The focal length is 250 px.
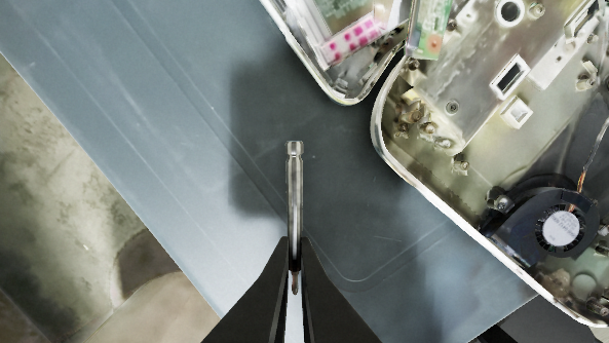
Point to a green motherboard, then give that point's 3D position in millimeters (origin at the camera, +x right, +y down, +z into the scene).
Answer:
[427,39], at (50, -54, 103)

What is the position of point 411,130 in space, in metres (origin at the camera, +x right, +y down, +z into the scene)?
(0.059, -0.023, 0.141)

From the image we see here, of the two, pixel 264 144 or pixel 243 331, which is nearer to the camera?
pixel 243 331

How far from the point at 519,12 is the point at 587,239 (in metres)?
0.133

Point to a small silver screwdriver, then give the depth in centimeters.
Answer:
[295, 208], 11.0 centimeters

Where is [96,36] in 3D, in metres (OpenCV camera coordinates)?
(-0.117, -0.075, 0.137)

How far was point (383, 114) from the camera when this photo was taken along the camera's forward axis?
13.8 cm

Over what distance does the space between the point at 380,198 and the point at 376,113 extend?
0.186 ft

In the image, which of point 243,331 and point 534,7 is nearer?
point 243,331

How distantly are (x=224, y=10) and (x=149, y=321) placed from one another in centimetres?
76.7

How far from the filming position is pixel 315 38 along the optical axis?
11.5 centimetres

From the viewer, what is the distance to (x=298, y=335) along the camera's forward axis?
0.161 meters

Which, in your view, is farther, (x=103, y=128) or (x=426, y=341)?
(x=426, y=341)

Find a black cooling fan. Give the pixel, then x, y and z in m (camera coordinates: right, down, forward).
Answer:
(531, 218), at (0.129, 0.027, 0.146)

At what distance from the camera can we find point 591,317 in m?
0.155

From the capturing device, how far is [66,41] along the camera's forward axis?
0.136 m

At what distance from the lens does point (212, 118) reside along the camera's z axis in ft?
0.475

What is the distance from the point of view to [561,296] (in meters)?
0.161

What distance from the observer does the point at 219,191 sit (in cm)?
14.9

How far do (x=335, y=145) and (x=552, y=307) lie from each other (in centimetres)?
97.4
